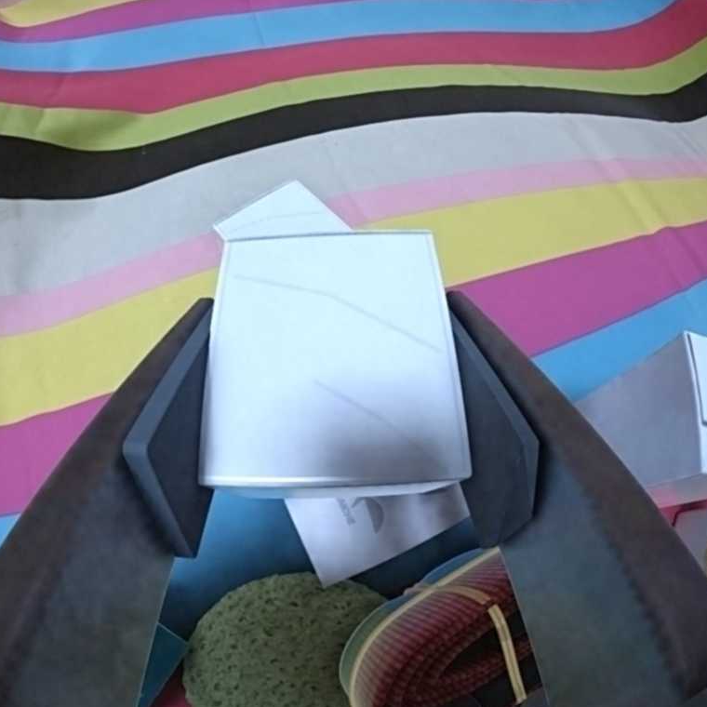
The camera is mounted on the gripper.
Seen from the camera, of the spot at pixel (425, 633) and the spot at pixel (501, 248) the further one is the spot at pixel (501, 248).
As far as I can tell, the white cube box at (374, 398) is 5.7 centimeters from the camera.
distance from the spot at pixel (704, 345) to the white cube box at (374, 398) is roughly 8.0 centimeters
Between the spot at pixel (501, 248) and the spot at pixel (198, 263), the distance is 14.6 centimeters.
The spot at pixel (406, 480) sits 5.2 centimeters from the camera.
The camera is separated from the spot at pixel (299, 121) by 21.9 centimeters.
Straight-line distance, the spot at pixel (299, 121) to the spot at pixel (406, 480): 23.9 centimeters.
Between the spot at pixel (198, 263) and the spot at pixel (704, 345), the one that comes first in depth is the spot at pixel (704, 345).
